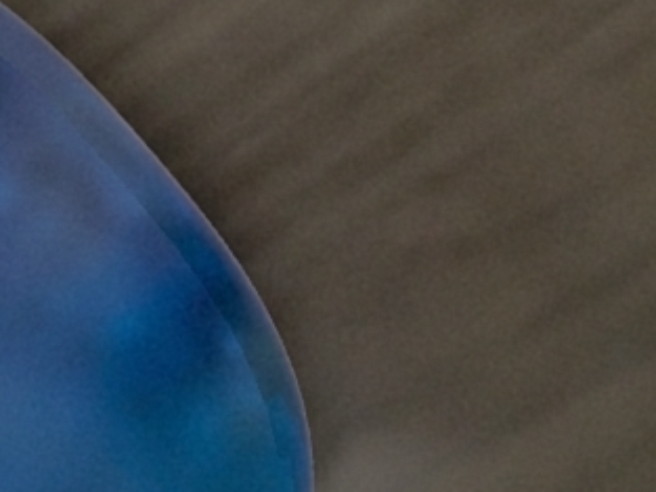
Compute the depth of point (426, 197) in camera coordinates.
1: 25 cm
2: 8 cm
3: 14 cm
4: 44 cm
3: 14 cm
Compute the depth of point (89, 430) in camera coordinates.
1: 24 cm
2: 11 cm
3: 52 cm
2: 11 cm
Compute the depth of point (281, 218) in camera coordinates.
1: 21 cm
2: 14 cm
2: 14 cm
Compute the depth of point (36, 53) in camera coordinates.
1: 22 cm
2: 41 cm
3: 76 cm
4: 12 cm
4: 12 cm
